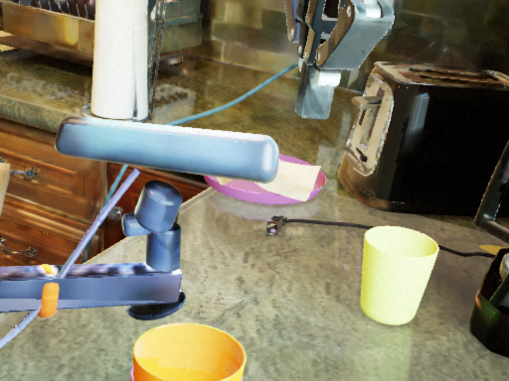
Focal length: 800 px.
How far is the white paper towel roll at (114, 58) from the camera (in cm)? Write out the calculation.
True span ≈ 9.7 cm
Endpoints: (93, 58), (151, 60)
Span in pixels = √((151 − 93)² + (60 − 58)²) = 58 px
Depth = focal length × true span ÷ span in pixels = 800 × 9.7 ÷ 58 = 133.8 cm
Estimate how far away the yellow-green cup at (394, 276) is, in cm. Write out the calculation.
True span ≈ 10.5 cm
Endpoints: (385, 324), (404, 228)
Span in pixels = √((404 − 385)² + (324 − 228)²) = 98 px
Depth = focal length × true span ÷ span in pixels = 800 × 10.5 ÷ 98 = 85.7 cm
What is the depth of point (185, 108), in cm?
149.3
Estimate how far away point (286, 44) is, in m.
1.832
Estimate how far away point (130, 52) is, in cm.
132.1
